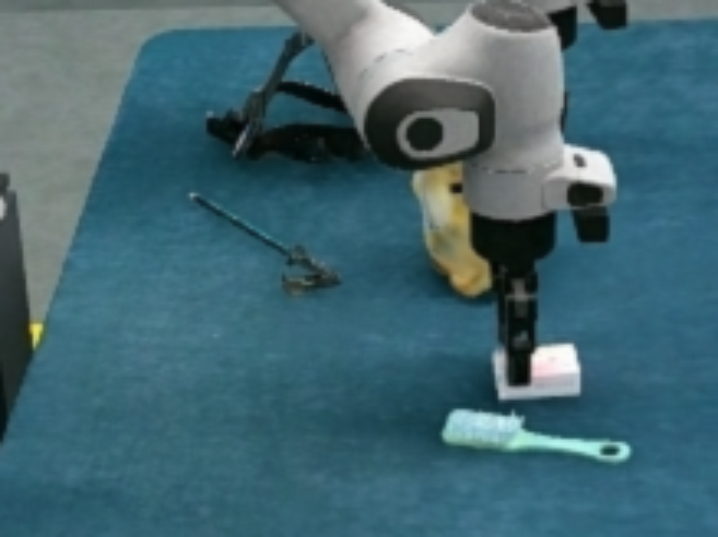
(1) Distance of the small white box at pixel (552, 381) from camera < 2 meters? Yes or no?
Solution: No.
(2) Which of these is closer to the viewer: the light green brush at pixel (493, 437) or the black head strap at pixel (240, 129)?
Solution: Should be the light green brush.
(3) For this image, determine the depth of the spot at pixel (604, 198). (Unit: metres)
Solution: Roughly 2.9 meters.
(4) Tell me the distance from the viewpoint to the spot at pixel (257, 322). (Unit: metres)
Solution: 3.1 meters or so.
(5) Need depth of the spot at pixel (621, 14) from the camera. (Unit: metres)
Solution: Estimated at 3.2 meters.
(6) Taking the spot at pixel (237, 440) as the reference, how far behind it is the spot at pixel (198, 50) in depth? (Unit: metres)
Solution: Approximately 0.7 meters.
